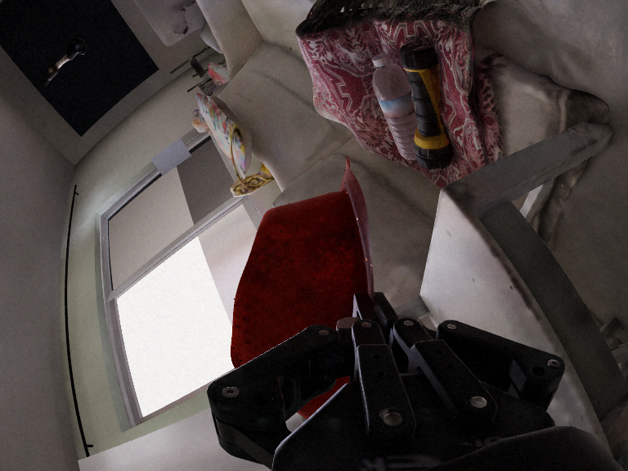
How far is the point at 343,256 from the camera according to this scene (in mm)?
181

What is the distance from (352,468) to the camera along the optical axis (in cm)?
5.2

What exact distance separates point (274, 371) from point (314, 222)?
118 mm

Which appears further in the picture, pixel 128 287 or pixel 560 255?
pixel 128 287

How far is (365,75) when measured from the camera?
457 millimetres

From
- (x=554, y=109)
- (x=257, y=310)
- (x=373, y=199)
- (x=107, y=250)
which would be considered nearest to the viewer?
(x=257, y=310)

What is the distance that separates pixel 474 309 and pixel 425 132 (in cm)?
27.8

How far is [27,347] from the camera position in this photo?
1.002m

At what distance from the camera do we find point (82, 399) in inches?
40.42

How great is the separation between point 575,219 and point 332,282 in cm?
39.3

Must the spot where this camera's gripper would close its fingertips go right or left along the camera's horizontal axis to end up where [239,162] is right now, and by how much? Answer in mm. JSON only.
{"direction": "left", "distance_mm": 272}

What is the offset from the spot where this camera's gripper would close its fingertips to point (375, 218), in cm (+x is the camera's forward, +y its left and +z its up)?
(46.9, -10.3, 7.7)

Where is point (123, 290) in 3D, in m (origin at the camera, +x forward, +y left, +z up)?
(1.388, 1.055, -0.305)

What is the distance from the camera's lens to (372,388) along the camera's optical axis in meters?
0.073

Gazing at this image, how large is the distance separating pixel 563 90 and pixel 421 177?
42.3 cm

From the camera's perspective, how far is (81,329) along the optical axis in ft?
4.071

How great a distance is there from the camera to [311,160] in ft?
2.897

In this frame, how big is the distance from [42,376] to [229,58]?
1969 millimetres

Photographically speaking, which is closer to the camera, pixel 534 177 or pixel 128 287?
pixel 534 177

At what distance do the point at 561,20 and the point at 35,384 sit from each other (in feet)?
6.951

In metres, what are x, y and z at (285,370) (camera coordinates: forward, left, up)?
(0.090, 0.009, -0.044)

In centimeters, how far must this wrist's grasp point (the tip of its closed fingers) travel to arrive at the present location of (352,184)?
7.8

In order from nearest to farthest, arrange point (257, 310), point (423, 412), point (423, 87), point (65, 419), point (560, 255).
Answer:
1. point (423, 412)
2. point (257, 310)
3. point (423, 87)
4. point (560, 255)
5. point (65, 419)

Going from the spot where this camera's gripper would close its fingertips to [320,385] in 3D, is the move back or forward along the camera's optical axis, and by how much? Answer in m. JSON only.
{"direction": "back", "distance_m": 0.053}

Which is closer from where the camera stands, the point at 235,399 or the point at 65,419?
the point at 235,399

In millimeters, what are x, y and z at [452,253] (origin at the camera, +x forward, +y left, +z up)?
(255, -129, -17)

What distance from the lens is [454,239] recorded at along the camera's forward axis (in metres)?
0.239
